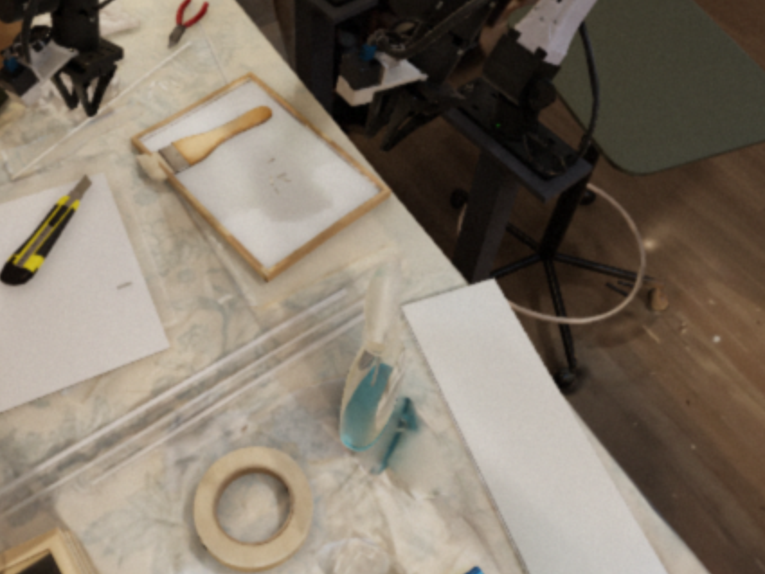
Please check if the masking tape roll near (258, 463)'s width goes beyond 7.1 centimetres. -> yes
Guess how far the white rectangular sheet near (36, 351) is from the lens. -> approximately 88.6 centimetres
